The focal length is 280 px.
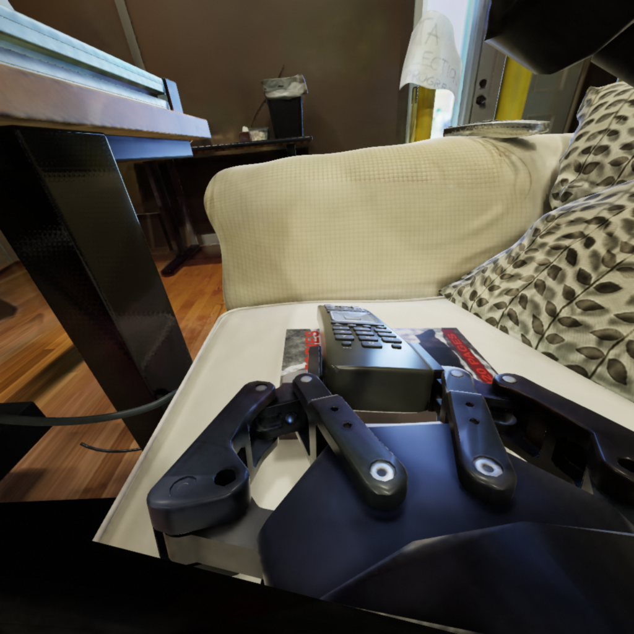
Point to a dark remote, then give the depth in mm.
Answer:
(377, 380), 122 mm

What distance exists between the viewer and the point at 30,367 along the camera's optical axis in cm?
115.3

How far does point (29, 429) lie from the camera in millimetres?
654

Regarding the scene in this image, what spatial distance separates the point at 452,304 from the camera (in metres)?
0.401

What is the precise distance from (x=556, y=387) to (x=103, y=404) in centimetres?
117.8

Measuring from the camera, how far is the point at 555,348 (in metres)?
0.272

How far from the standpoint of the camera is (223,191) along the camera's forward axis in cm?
43.7

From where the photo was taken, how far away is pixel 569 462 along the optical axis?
0.316 ft

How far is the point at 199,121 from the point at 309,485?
0.540m

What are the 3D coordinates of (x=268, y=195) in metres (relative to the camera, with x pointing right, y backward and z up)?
(-0.073, -0.420, 0.181)

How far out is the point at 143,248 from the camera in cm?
30.4

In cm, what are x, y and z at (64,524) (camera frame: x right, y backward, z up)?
(-47.6, -52.8, -39.1)

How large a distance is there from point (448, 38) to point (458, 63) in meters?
0.087

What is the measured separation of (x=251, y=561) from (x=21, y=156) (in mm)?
273

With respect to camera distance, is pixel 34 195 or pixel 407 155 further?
pixel 407 155

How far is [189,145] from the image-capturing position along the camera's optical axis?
0.457 meters

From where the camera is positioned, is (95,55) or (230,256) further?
(230,256)

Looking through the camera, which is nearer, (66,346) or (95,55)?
(95,55)
